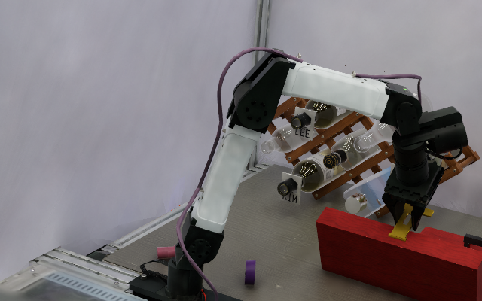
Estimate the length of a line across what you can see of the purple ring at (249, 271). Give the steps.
Physical size ≈ 4.7 cm
Edges: (249, 285), (250, 260)
Apparent size = √((250 − 249)² + (285 − 260)²) = 25 px
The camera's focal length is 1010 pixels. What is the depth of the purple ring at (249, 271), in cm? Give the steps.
Distance = focal length × physical size ÷ apparent size = 1010 × 4.7 ÷ 25 = 189.9 cm
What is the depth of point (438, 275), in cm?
181.3
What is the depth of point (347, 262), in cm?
192.2
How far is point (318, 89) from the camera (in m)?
1.68
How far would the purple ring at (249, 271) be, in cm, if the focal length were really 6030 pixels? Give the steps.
Distance = focal length × physical size ÷ apparent size = 6030 × 4.7 ÷ 25 = 1133.6 cm
